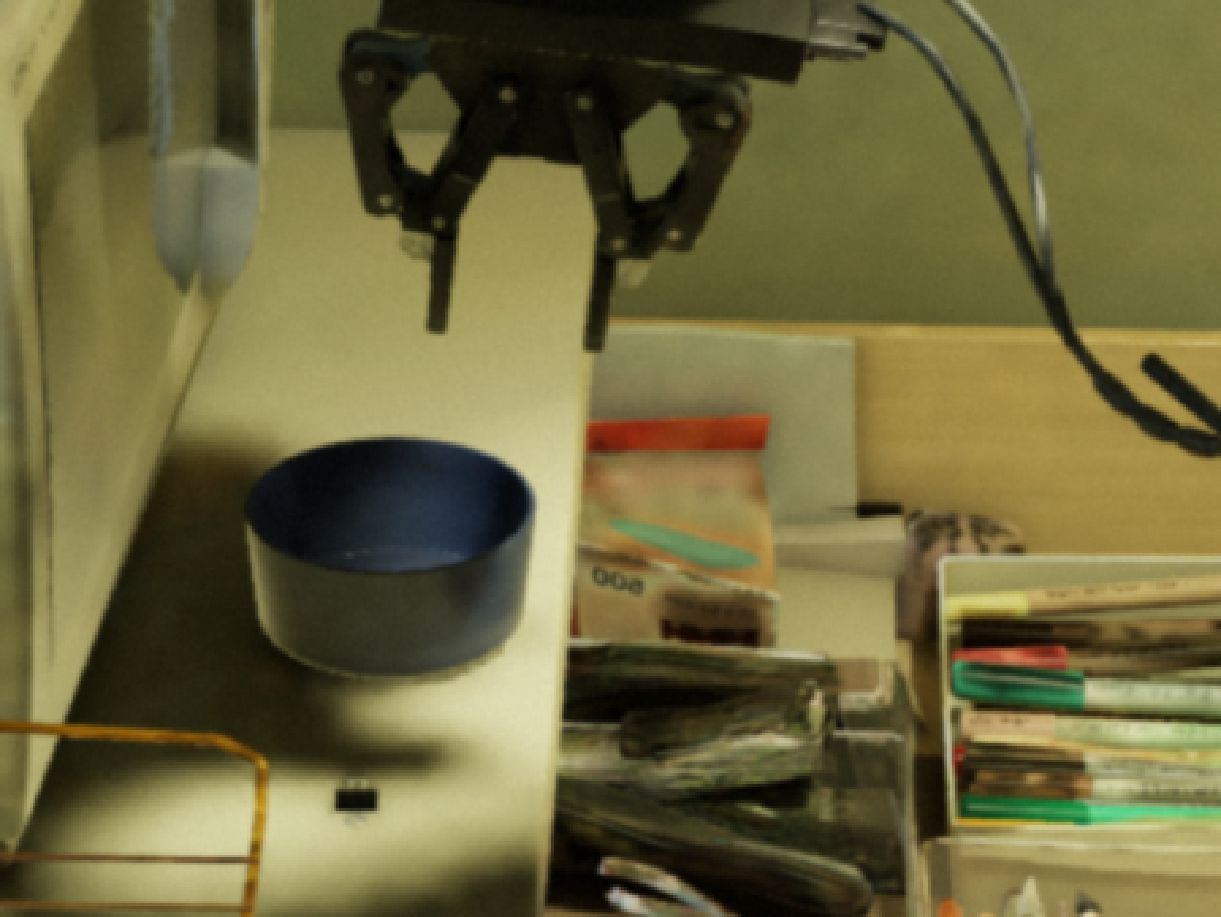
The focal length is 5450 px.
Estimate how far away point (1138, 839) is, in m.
2.217
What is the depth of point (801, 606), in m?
2.416
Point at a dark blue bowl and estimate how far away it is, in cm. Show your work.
Location: (451, 538)
Opposite edges: (249, 557), (531, 557)
Size in the image = 531 − 249 = 282 px
True size ≈ 10.3 cm
Depth = focal length × true size ÷ size in the image = 5450 × 10.3 ÷ 282 = 199.1 cm
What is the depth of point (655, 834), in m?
2.206
